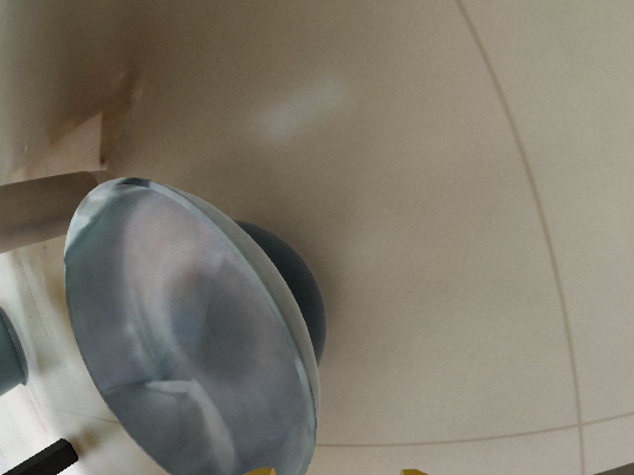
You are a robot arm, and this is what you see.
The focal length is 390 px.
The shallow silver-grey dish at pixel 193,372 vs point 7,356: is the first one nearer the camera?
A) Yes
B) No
A)
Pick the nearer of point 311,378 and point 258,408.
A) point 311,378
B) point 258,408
A)
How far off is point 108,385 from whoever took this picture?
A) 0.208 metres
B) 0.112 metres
A)
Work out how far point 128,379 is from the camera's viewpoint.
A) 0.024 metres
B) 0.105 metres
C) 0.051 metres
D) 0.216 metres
D)
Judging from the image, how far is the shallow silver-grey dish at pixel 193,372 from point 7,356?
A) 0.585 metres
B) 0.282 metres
A)
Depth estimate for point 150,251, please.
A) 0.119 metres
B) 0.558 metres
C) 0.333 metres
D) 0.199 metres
D)
